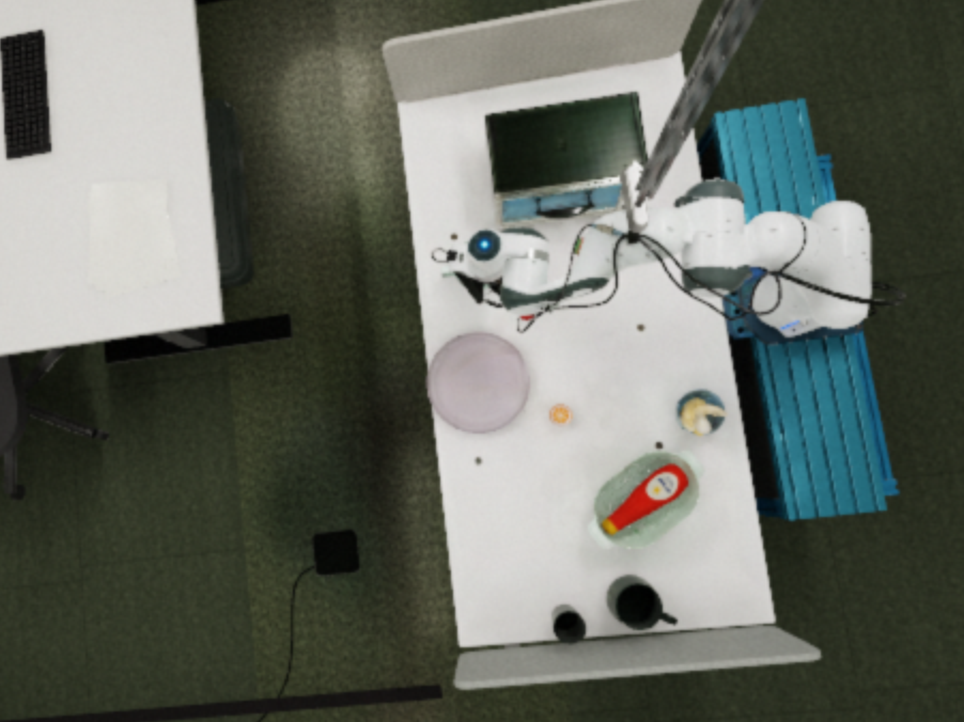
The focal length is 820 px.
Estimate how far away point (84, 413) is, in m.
2.93
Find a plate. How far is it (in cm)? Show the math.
Pixel: (484, 368)
Edge pixels: (428, 382), (530, 382)
Apparent size = 530 - 428 = 102 px
Real size ≈ 26.5 cm
Depth = focal length * real size / apparent size = 820 * 26.5 / 102 = 213.0 cm
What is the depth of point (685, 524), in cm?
204.2
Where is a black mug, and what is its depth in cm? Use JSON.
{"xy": [640, 607], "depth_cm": 202.9}
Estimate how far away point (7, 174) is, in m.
2.27
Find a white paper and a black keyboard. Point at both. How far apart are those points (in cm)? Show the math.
White paper: at (120, 257), depth ≈ 218.6 cm
Black keyboard: at (28, 122), depth ≈ 226.0 cm
Difference in the image plane ≈ 46.9 cm
Depth difference = 226.0 - 218.6 = 7.4 cm
Distance = sqrt(difference in the image plane^2 + depth difference^2) = sqrt(46.9^2 + 7.4^2) = 47.5 cm
